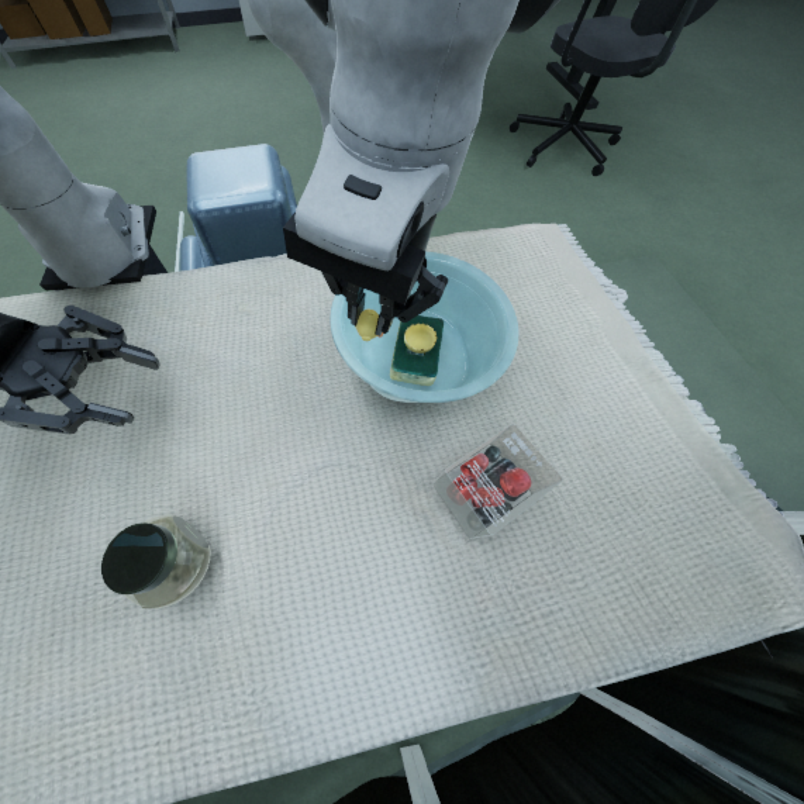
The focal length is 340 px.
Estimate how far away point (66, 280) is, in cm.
61.1
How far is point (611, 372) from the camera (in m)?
0.54
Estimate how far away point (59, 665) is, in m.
0.38
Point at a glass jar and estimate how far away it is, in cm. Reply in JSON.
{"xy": [187, 549], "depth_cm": 36.5}
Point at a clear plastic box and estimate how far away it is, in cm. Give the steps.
Pixel: (475, 486)
Edge pixels: (453, 514), (537, 449)
Size in the image = sqrt((537 - 453)**2 + (514 - 449)**2) = 106 px
Actual size ~ 12.8 cm
Distance = focal length * actual size / size in the image = 340 * 12.8 / 106 = 41.1 cm
